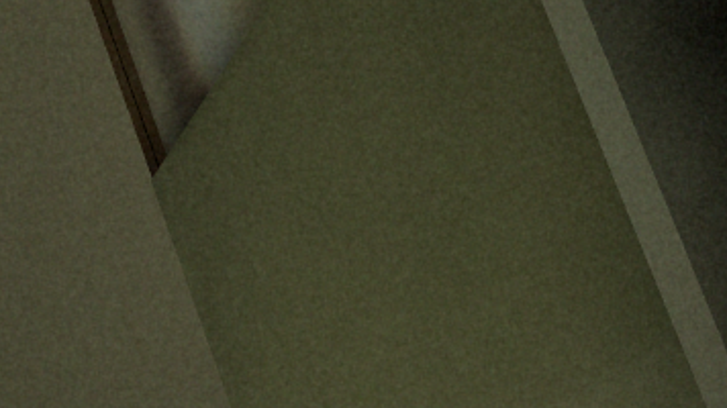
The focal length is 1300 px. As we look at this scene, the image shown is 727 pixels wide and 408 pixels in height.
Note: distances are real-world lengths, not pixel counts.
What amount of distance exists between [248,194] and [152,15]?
788mm

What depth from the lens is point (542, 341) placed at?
1.866m

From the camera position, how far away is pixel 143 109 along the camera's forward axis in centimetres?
385.2

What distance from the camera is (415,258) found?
2203mm

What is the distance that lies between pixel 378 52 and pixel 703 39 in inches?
29.69

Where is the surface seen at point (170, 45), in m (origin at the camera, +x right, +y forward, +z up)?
(-0.502, 3.454, 0.415)

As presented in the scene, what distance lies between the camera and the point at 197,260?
3.614 meters

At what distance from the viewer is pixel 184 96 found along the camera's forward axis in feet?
11.402

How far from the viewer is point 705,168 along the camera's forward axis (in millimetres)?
1386

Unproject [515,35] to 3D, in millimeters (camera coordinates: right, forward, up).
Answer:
(196, 1671, 218)

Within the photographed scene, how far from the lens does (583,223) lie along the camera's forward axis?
5.442ft

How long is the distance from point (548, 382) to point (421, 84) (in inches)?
19.01

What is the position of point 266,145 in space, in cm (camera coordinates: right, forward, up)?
(-20.2, 276.0, 12.3)

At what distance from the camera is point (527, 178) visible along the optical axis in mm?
1757

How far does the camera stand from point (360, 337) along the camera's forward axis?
2.580 m
